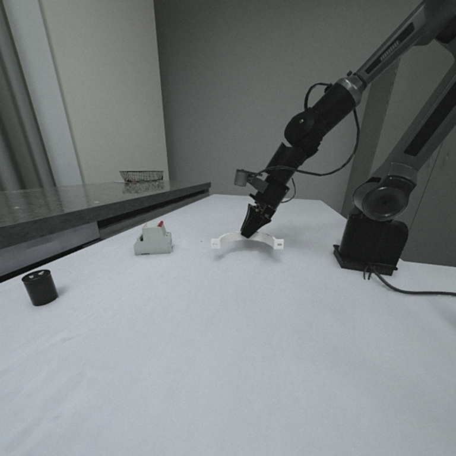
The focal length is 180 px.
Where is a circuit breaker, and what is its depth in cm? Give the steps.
Location: (155, 238)
Edges: (151, 222), (153, 254)
Size in the image = √((153 − 151)² + (254 − 222)²) = 32 px
Actual size ≈ 7.3 cm
Depth = focal length × actual size / size in the image = 180 × 7.3 / 32 = 41.1 cm
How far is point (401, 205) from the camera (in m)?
0.290
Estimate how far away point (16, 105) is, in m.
0.742
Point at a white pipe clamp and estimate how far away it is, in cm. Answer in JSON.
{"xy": [271, 241], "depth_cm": 37.2}
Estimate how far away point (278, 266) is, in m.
0.364
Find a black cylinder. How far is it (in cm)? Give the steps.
Location: (38, 285)
Edges: (34, 271), (45, 304)
Size in the image = √((45 − 34)² + (304 − 271)²) = 35 px
Actual size ≈ 5.1 cm
Depth = focal length × actual size / size in the image = 180 × 5.1 / 35 = 26.2 cm
